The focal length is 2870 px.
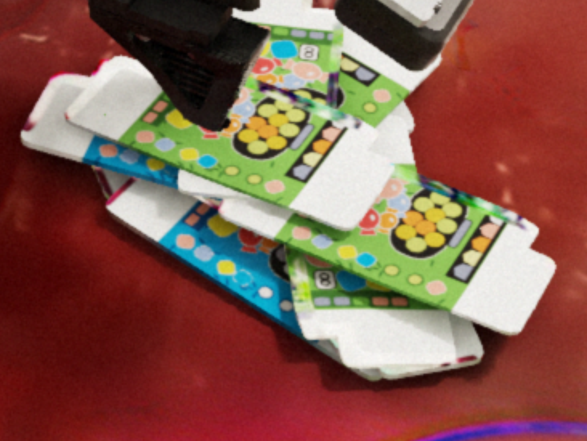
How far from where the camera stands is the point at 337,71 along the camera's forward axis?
1.20 meters

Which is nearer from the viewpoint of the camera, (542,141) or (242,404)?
(242,404)

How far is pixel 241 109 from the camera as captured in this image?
118.0 cm

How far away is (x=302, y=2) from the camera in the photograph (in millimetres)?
1232

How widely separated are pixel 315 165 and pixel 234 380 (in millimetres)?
100

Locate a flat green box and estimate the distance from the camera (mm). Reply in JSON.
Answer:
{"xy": [295, 130], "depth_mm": 1173}

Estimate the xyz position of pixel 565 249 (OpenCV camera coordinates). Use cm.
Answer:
(11.1, 1.2, 117.1)

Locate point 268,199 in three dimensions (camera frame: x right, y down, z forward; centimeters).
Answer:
(-1.0, -0.8, 114.5)

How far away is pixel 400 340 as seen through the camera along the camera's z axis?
1.12 m

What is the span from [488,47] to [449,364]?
0.601ft

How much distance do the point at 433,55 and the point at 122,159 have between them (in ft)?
0.58

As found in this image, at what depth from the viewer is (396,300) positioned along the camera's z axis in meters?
1.13

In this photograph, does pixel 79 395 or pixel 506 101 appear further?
pixel 506 101

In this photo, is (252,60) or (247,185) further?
(247,185)

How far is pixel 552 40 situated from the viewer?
4.093 feet

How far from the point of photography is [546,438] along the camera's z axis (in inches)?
43.63

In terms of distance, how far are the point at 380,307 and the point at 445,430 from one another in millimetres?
58

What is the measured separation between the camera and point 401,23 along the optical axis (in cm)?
103.2
